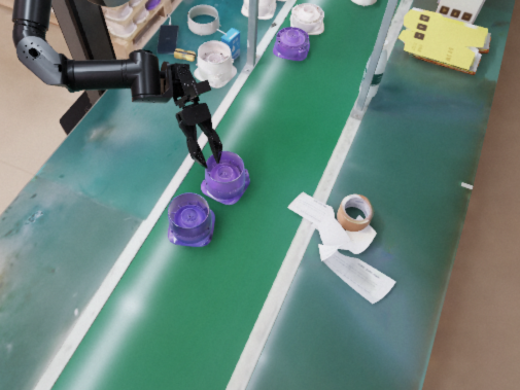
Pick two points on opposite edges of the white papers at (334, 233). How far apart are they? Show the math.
Real span: about 39.4 cm
Edge pixels: (295, 198), (393, 286)
Span in pixels = sqrt((393 - 295)^2 + (286 - 198)^2) = 132 px
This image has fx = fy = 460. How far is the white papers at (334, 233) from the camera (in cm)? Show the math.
Depth = focal length * real span / span in pixels = 460 * 39.4 / 132 = 137.3 cm
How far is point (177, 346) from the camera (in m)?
1.209
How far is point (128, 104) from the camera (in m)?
1.616
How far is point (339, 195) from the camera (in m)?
1.460
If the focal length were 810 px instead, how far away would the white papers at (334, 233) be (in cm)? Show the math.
Depth = focal length * real span / span in pixels = 810 * 39.4 / 132 = 241.8 cm
